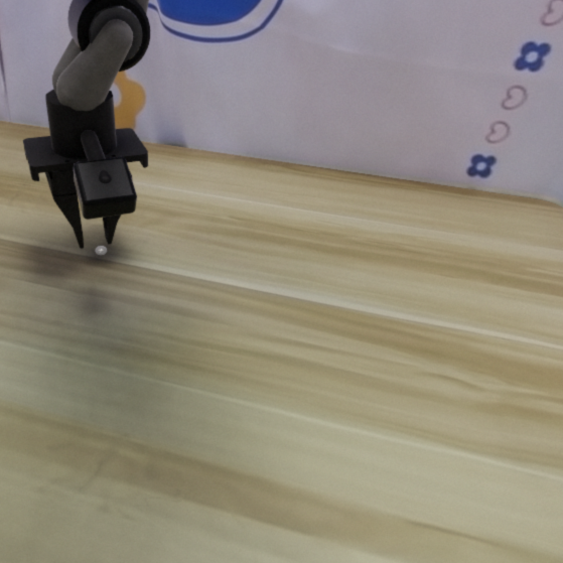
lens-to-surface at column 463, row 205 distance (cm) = 72.2
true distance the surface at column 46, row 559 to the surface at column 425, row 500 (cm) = 23.5
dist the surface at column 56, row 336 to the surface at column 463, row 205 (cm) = 49.1
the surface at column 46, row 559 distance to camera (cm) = 31.5
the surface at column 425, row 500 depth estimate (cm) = 38.2
